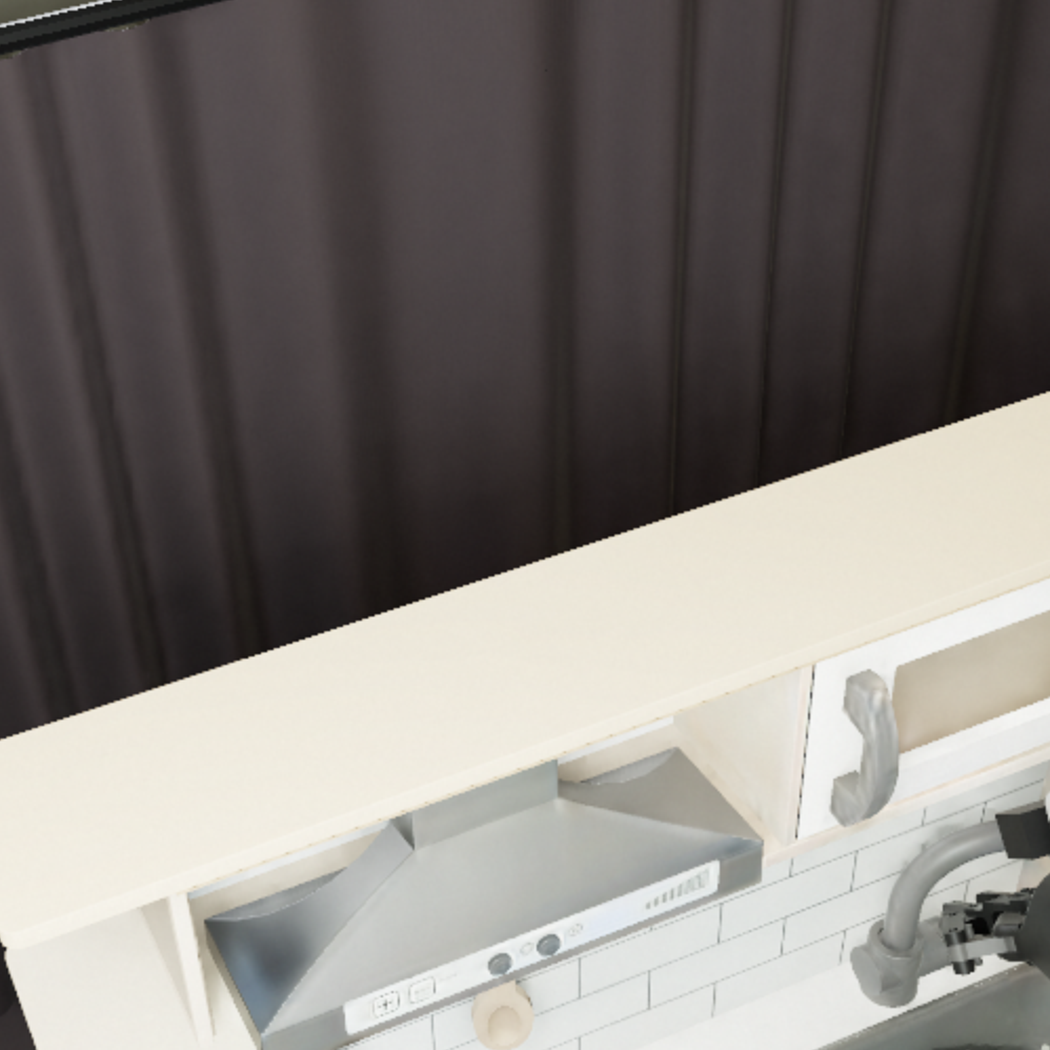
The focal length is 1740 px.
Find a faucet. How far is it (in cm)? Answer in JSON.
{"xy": [878, 985], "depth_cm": 111.9}
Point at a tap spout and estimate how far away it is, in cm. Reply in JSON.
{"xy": [914, 891], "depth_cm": 108.0}
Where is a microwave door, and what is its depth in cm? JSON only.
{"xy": [880, 729], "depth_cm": 83.9}
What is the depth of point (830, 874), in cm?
110.5
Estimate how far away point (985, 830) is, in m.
1.063
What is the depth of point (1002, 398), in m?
2.038
